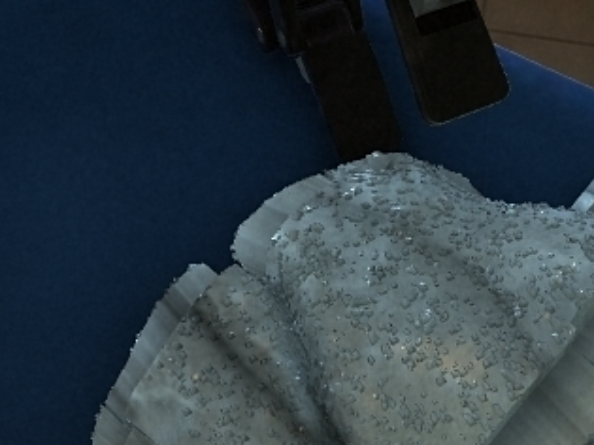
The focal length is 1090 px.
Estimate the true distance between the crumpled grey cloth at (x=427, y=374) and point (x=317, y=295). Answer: 34 mm.
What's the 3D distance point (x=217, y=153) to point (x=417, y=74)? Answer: 104 mm.
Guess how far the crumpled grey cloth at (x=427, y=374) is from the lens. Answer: 266 mm.
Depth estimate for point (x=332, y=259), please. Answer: 280 mm.
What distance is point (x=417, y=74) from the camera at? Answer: 279 mm.
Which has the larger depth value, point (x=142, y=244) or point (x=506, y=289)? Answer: Point (x=142, y=244).
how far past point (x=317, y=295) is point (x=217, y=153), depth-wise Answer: 89 mm.
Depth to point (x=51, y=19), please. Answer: 393 mm.
